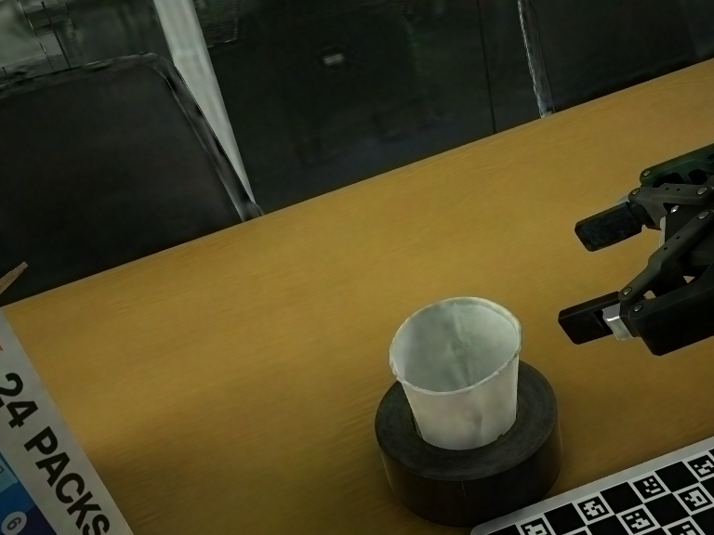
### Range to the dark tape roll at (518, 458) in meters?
0.494 m from the camera.

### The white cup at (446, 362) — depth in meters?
Around 0.565 m.

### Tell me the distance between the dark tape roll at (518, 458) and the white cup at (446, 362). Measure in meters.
Roughly 0.096 m in a straight line.

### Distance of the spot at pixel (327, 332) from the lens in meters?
About 0.731 m.

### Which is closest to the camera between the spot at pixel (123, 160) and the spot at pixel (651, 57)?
The spot at pixel (123, 160) is the nearer one.

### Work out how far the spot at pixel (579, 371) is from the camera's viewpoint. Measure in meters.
Its depth is about 0.613 m.

